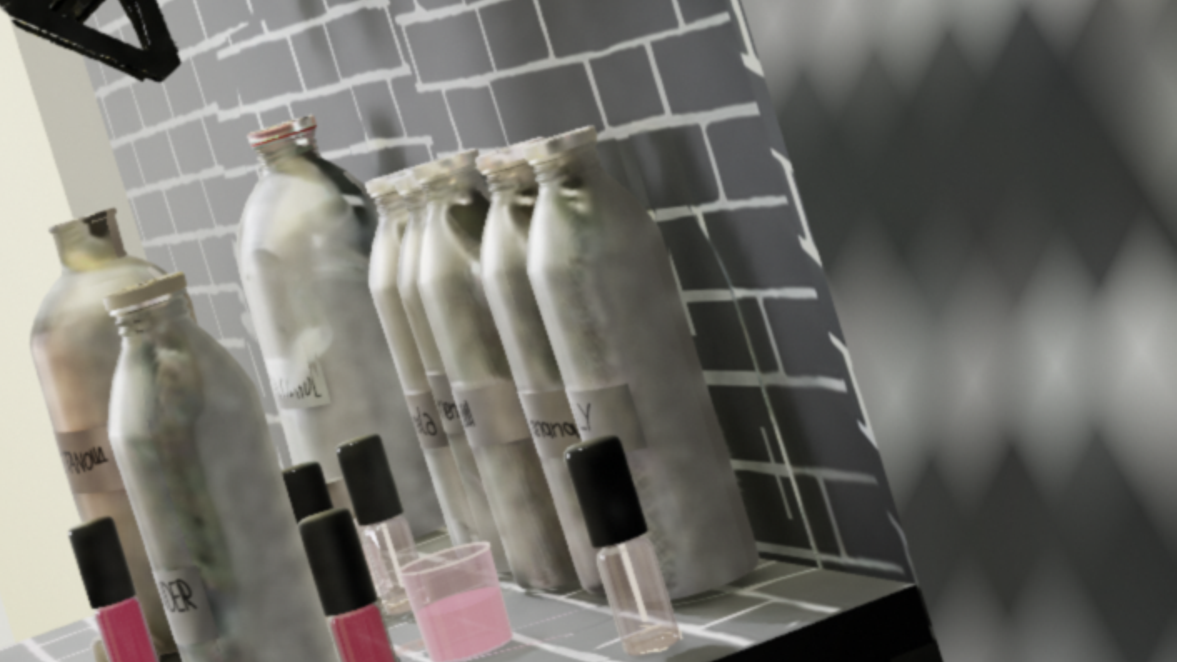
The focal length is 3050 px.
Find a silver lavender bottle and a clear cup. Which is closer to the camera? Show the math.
Silver lavender bottle: at (189, 504), depth ≈ 121.2 cm
Clear cup: at (475, 621), depth ≈ 138.9 cm
Comparison: 121.2 < 138.9
Closer to the camera: silver lavender bottle
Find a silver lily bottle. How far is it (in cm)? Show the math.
Position in the image: (622, 337)
Opposite edges: (563, 151), (699, 593)
Size in pixels = sqrt((699 - 563)^2 + (593 - 151)^2) = 462 px
Actual size ≈ 20.6 cm
Distance = focal length * actual size / size in pixels = 3050 * 20.6 / 462 = 136.0 cm
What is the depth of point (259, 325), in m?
1.802
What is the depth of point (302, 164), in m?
1.788
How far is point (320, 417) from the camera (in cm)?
178.7
